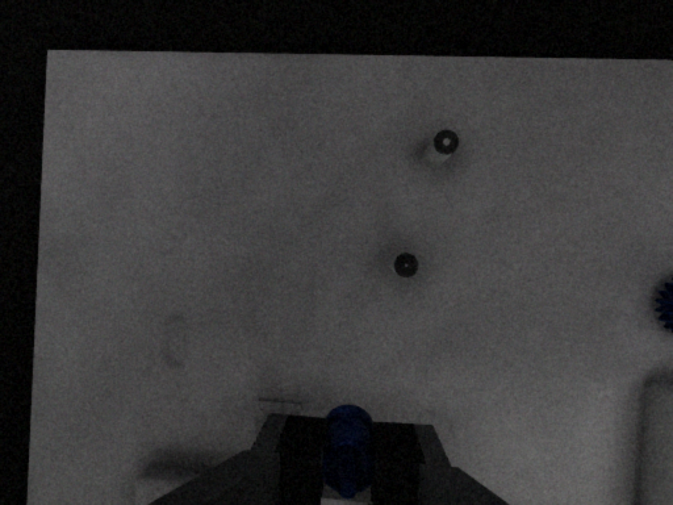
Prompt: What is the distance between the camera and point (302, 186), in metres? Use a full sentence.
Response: From the lens, point (302, 186) is about 0.122 meters away.

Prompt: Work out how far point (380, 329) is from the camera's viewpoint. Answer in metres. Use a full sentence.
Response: The distance between the lens and point (380, 329) is 0.120 meters.

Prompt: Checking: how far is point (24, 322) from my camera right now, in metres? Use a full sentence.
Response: In camera coordinates, point (24, 322) has a depth of 0.136 meters.

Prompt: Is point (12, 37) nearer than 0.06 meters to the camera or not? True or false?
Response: False

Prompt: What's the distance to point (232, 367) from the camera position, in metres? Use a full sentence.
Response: Looking through the camera, point (232, 367) is about 0.124 meters away.

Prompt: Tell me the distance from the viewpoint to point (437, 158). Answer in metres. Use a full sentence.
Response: The range from the camera to point (437, 158) is 0.106 meters.

